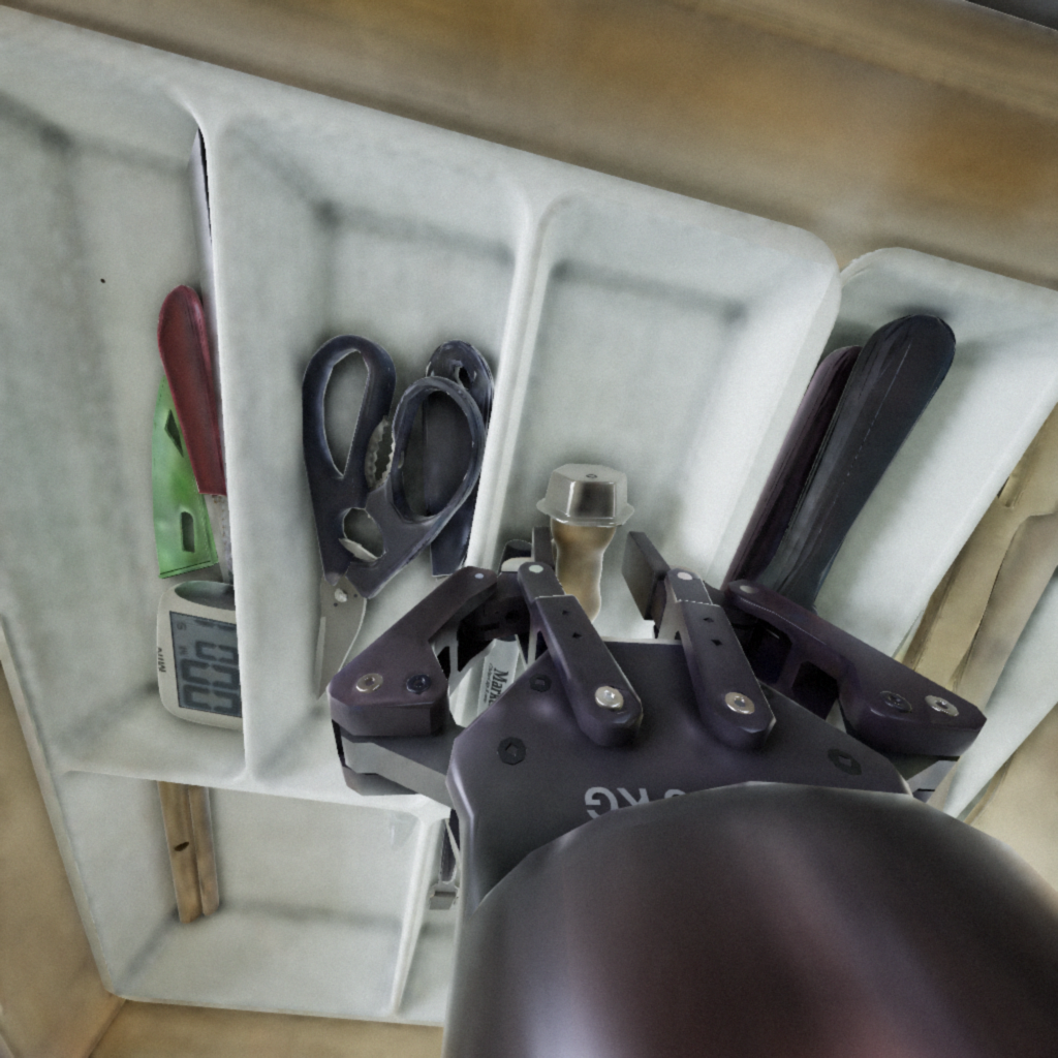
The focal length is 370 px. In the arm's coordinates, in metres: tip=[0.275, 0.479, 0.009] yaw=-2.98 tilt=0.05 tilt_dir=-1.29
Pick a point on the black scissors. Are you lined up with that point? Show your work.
Black scissors: pixel (352, 565)
Going straight down, the gripper lands at: (580, 534)
Error right in the picture ~ -0.109 m
Error up in the picture ~ -0.019 m
Picture right, in the arm's axes = (cos(yaw), sin(yaw)) = (cos(-2.98), sin(-2.98)) = (-0.987, -0.161)
Picture up, in the arm's axes = (-sin(yaw), cos(yaw)) = (0.161, -0.987)
Move = error right * picture right + error up * picture up = -0.109 * (-0.987, -0.161) + (-0.019) * (0.161, -0.987) = (0.105, 0.036) m
Target = tip + move = (0.275, 0.479) + (0.105, 0.036) = (0.380, 0.515) m
Length of the move = sqrt(0.105**2 + 0.036**2) = 0.111 m
Lined up (within 0.02 m)? 0.111 >= 0.02, so no
